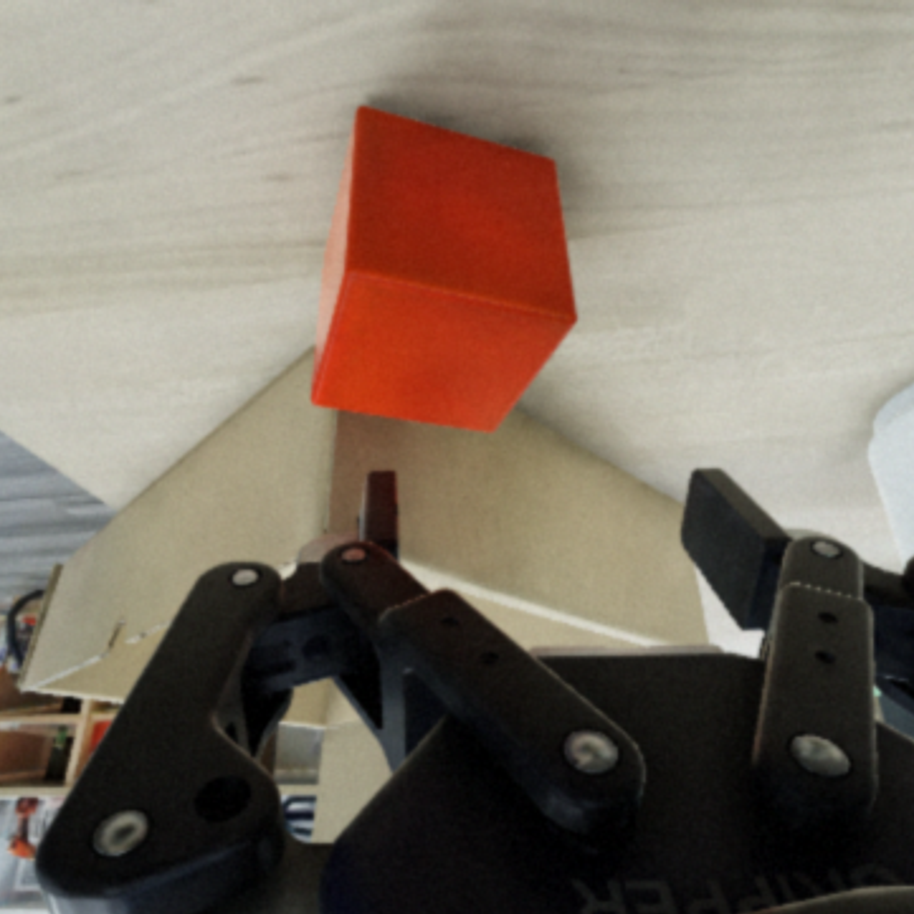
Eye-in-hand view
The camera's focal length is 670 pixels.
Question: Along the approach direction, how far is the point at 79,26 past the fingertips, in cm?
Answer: Approximately 1.8 cm.

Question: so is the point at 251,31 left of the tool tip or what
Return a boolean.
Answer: True

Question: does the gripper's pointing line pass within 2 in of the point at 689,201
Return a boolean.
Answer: False

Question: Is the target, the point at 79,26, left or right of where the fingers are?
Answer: Left.

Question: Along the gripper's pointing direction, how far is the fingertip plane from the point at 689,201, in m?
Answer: Approximately 0.040 m.

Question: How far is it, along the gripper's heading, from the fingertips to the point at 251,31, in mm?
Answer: Approximately 17 mm.

